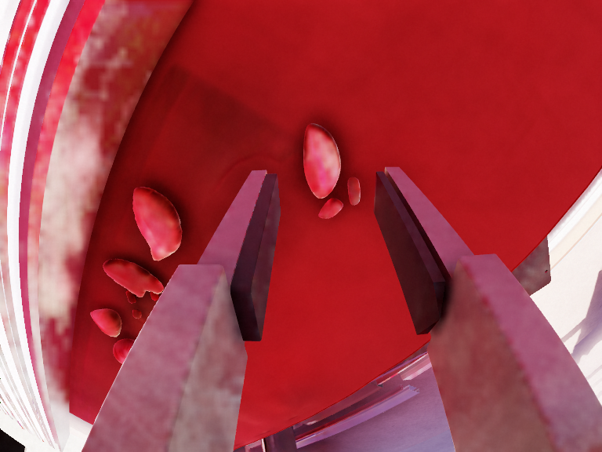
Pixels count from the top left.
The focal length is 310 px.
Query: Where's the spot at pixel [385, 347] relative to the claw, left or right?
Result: right
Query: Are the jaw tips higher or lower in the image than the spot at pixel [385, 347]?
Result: higher
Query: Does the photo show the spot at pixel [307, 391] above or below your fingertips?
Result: below
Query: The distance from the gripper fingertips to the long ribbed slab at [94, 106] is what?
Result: 7.6 centimetres
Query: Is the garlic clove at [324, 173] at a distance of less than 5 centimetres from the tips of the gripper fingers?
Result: yes
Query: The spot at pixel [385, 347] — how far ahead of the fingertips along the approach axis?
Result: 3.9 centimetres
